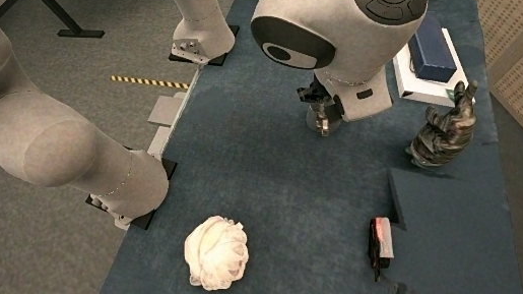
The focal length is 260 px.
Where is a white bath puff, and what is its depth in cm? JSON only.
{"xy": [208, 257], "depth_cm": 45.3}
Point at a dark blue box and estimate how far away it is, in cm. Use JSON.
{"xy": [434, 74], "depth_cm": 56.8}
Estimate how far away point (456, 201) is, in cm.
47.2
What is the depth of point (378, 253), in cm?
41.6
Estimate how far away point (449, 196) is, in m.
0.479
